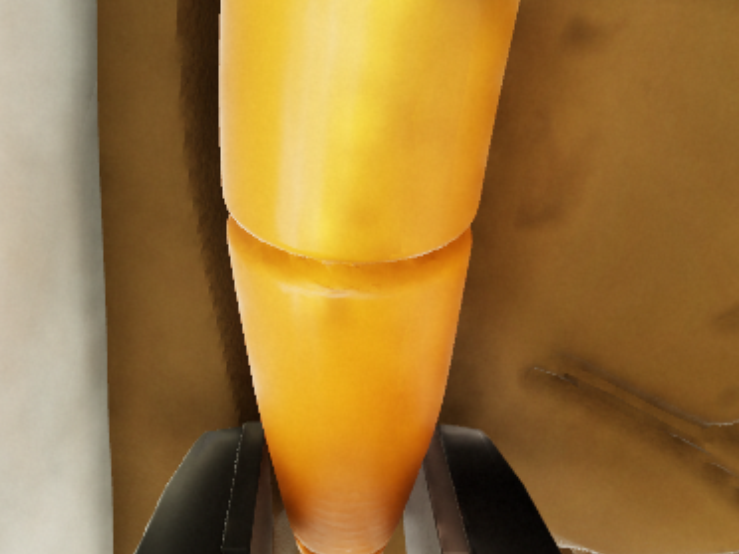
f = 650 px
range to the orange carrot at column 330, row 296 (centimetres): 7.0
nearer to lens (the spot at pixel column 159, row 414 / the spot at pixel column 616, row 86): spot at pixel column 616, row 86
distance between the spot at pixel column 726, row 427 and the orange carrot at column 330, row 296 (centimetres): 7.9
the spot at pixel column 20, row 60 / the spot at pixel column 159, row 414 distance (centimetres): 7.0
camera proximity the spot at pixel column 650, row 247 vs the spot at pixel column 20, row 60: spot at pixel column 20, row 60
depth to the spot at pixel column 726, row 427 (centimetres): 11.1
